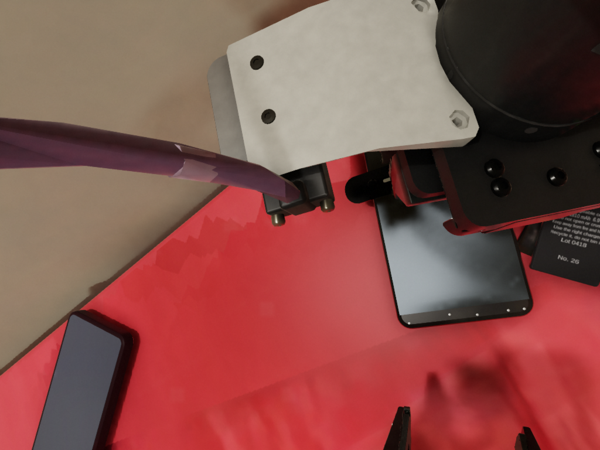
Measure the straight-line distance from the dark grey phone located at (78, 371) to the spot at (252, 48). Answer in a sentence. -> As the crow flies, the dark grey phone located at (78, 371) to the spot at (252, 48) is 32.3 cm.
From where this photo was taken, how far away is the dark grey phone located at (78, 371)? Answer in a sentence. -> In camera coordinates, the dark grey phone located at (78, 371) has a depth of 31.5 cm.
Measure how far the spot at (300, 17) and the spot at (253, 174) are from each other. Answer in a sentence. -> Measured in 3D, the distance from the spot at (300, 17) to the spot at (253, 174) is 6.2 cm.
Please tell me the depth of the spot at (58, 194) as seen from the camera. Answer in a sentence. -> From the viewpoint of this photo, the spot at (58, 194) is 22.9 cm away.
What's the as-the-crow-flies distance from the spot at (401, 156) to the spot at (490, 170)? Answer in a sentence. -> Between the spot at (401, 156) and the spot at (490, 170), the distance is 3.3 cm.
Tell me if the spot at (300, 17) is farther away than the spot at (583, 229). Reply YES or NO. -> NO
Going by depth from the camera, is the spot at (401, 156) the nearer one relative to the spot at (253, 174)? Reply YES or NO. -> NO
I need to know: is the spot at (490, 170) over 6 cm from the camera? Reply YES or NO. -> YES
